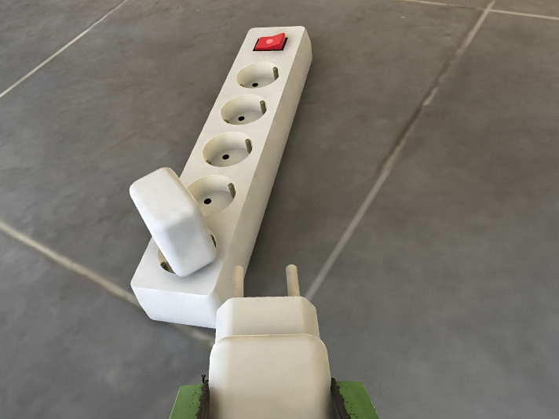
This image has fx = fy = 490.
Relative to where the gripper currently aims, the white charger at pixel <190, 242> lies 3.9 centimetres left and 3.8 centimetres up.
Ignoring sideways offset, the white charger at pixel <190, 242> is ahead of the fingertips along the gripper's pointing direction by 12.8 centimetres.
